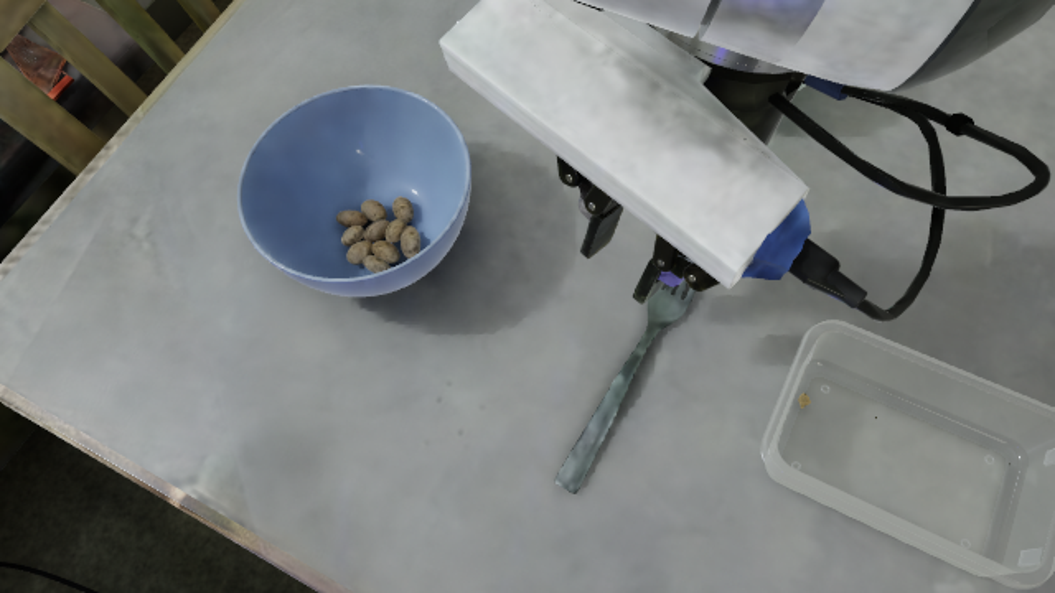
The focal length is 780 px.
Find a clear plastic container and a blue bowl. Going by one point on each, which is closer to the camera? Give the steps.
Clear plastic container: at (872, 410), depth ~ 49.0 cm
Blue bowl: at (406, 157), depth ~ 56.6 cm
Compare the depths: 49.0 < 56.6
Answer: clear plastic container
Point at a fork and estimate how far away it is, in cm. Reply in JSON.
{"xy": [584, 453], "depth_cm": 48.6}
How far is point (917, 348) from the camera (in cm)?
50.7
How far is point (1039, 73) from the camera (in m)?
0.594
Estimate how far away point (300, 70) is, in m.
0.639
